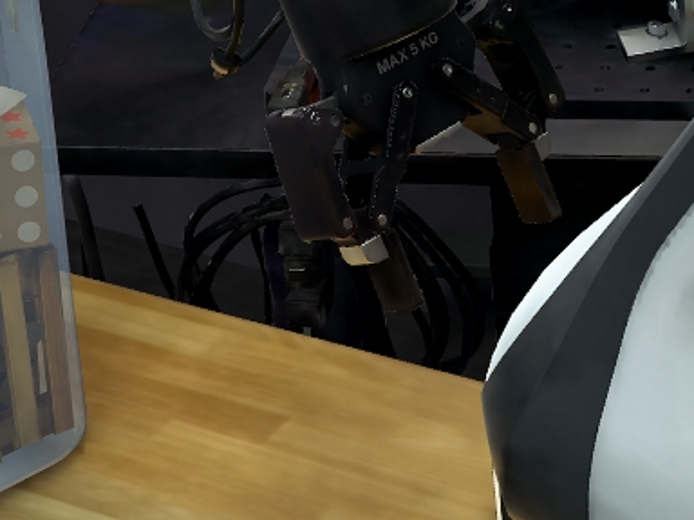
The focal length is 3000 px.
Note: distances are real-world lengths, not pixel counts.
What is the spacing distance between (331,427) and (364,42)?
254 millimetres

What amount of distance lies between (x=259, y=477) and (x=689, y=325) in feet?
2.360

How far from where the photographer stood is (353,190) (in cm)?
132.9

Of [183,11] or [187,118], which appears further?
[183,11]

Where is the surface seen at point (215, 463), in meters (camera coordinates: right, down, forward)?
(-0.064, 0.099, 1.460)

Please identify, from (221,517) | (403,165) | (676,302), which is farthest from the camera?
(221,517)

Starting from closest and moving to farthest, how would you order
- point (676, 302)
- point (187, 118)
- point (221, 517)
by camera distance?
point (676, 302), point (221, 517), point (187, 118)

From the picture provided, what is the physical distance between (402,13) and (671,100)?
1.246ft

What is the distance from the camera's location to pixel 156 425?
1494mm

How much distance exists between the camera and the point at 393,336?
2918 mm

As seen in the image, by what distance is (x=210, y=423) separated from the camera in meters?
1.491

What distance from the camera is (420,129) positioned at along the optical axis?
52.29 inches

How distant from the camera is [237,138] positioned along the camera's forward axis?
5.498ft

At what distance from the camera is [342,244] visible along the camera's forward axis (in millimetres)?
1317

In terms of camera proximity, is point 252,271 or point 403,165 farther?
point 252,271

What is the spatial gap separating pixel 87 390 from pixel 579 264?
2.598 feet

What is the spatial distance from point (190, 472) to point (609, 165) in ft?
1.028

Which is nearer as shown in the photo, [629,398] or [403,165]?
[629,398]

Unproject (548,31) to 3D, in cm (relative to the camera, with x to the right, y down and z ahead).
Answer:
(11.6, -13.2, 172.4)

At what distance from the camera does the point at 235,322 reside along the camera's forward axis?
1571 millimetres

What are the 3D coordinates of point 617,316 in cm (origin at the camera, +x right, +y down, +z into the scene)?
(6.7, 1.4, 74.8)

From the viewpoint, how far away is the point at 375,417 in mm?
1481

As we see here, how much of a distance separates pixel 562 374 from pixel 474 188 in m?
2.404
